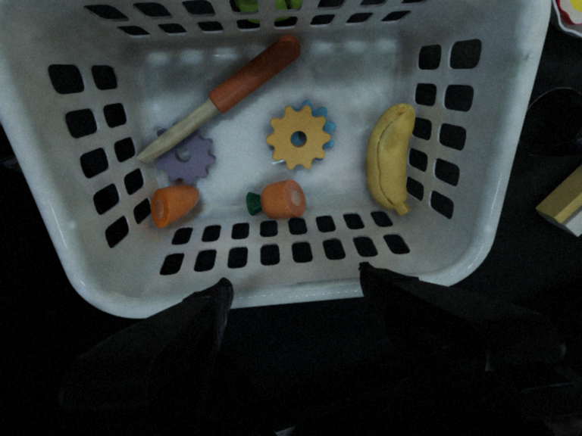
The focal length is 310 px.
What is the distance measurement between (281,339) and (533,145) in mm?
318

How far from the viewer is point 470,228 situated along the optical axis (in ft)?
0.685

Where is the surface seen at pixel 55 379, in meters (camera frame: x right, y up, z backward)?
(-0.152, -0.104, -0.203)

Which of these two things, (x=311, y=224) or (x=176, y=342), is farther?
(x=311, y=224)

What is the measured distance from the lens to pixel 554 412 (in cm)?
6.5

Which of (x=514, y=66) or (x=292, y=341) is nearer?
(x=514, y=66)

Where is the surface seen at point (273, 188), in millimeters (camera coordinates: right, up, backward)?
(-15, 26, -268)

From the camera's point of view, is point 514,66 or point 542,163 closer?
point 514,66

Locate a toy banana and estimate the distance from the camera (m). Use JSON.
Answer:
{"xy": [377, 172], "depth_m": 0.263}

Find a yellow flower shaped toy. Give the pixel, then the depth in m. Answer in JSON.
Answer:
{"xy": [280, 128], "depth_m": 0.251}

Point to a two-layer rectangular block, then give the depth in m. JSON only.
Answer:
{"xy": [563, 203], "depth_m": 0.297}

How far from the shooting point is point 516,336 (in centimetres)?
7.6

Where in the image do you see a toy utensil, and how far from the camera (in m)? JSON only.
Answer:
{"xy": [261, 71], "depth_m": 0.232}

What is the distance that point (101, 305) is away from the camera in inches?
7.96

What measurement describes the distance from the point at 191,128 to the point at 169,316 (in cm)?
18.0

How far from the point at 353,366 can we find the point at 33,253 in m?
0.367

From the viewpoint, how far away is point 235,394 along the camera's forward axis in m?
0.390

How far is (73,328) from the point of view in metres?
0.229

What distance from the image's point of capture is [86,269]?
0.641ft

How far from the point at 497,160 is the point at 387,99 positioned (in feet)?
0.378

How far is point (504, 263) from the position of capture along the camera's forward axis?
14.06 inches
